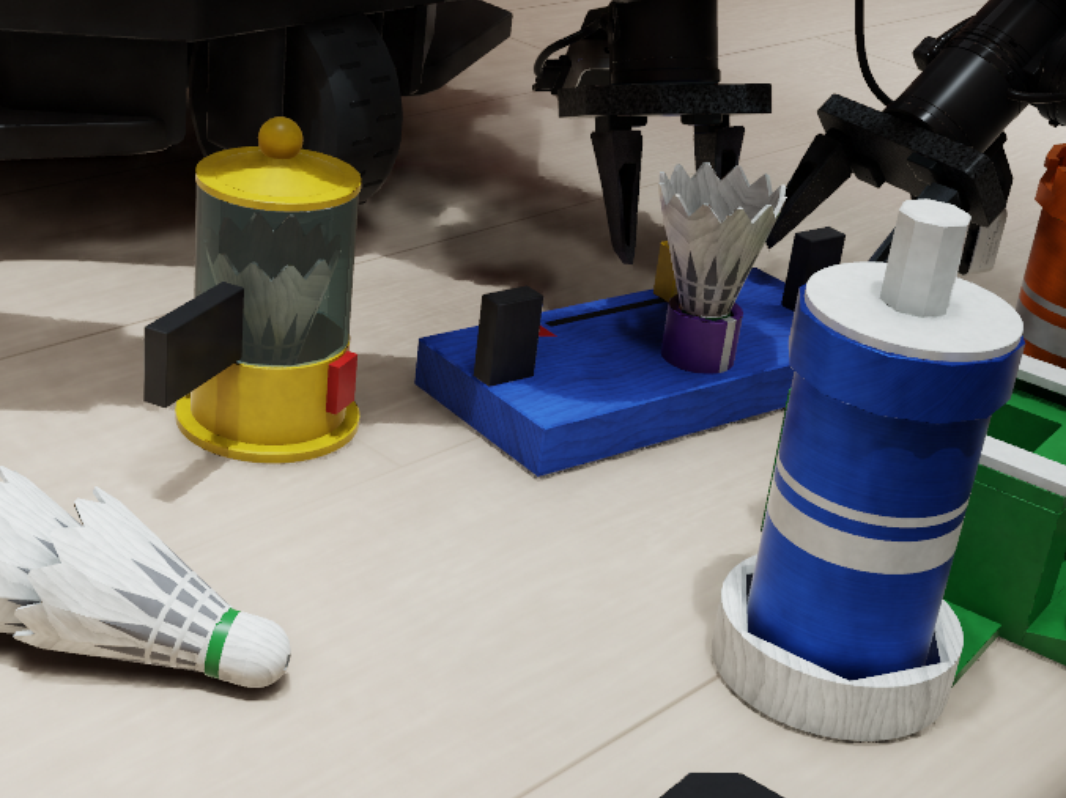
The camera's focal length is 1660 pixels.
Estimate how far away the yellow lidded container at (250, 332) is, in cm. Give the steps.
True size ≈ 14.4 cm
Edges: (250, 462), (252, 146)
Size in the image = √((252 − 250)² + (462 − 146)²) = 316 px
Distance from the camera = focal length × true size ÷ size in the image = 1660 × 14.4 ÷ 316 = 75.6 cm
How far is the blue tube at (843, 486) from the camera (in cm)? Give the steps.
True size ≈ 7.1 cm
Edges: (775, 471), (965, 515)
Size in the image = √((965 − 775)² + (515 − 471)²) = 195 px
Distance from the camera = focal length × true size ÷ size in the image = 1660 × 7.1 ÷ 195 = 60.4 cm
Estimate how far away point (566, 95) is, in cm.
88.5
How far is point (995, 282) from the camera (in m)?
1.079
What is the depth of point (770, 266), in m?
1.060
